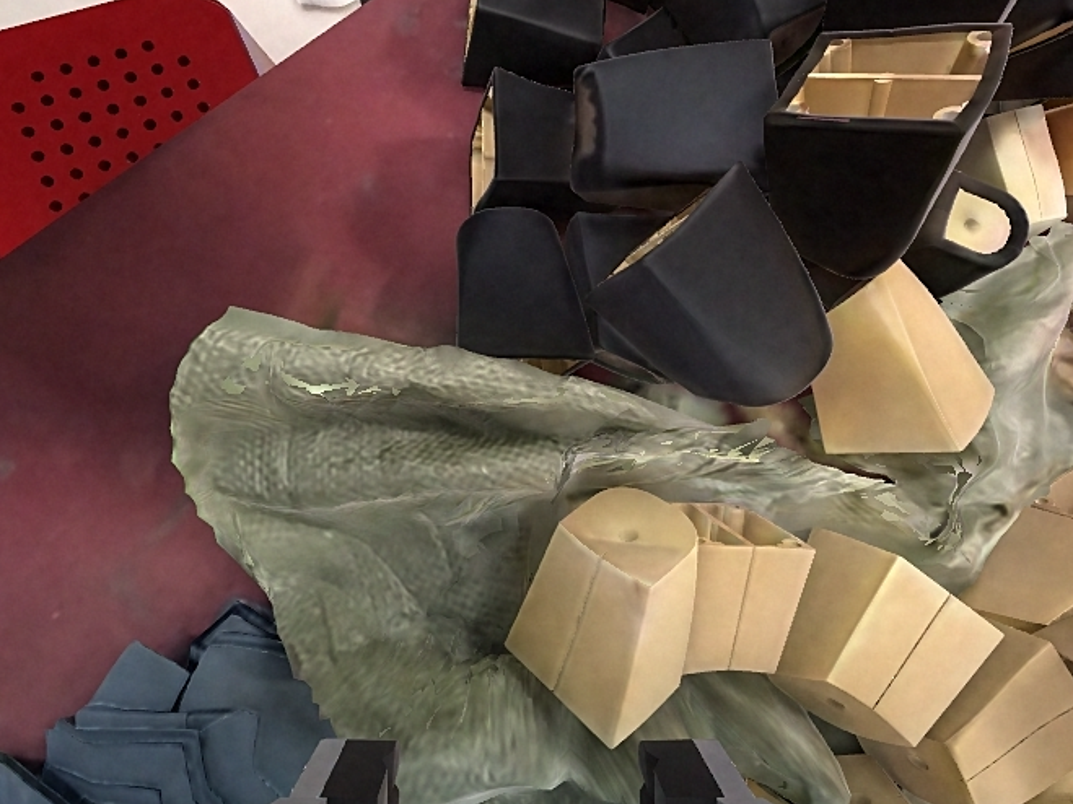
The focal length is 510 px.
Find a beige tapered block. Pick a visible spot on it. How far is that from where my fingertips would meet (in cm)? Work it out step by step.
Where the fingertips would meet: at (519, 771), depth ≈ 9.9 cm
Beige tapered block: at (626, 585), depth ≈ 18.2 cm
Ahead = object depth - fingertip depth = 18.2 - 9.9 = 8.3 cm
Right of the fingertips ≈ 4.0 cm
Down from the fingertips ≈ 0.2 cm
Distance = √(ahead² + right² + down²) = √(8.3² + 4.0² + 0.2²) = 9.2 cm
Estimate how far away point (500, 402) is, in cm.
18.5
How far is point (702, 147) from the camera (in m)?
0.19
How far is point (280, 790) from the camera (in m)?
0.20
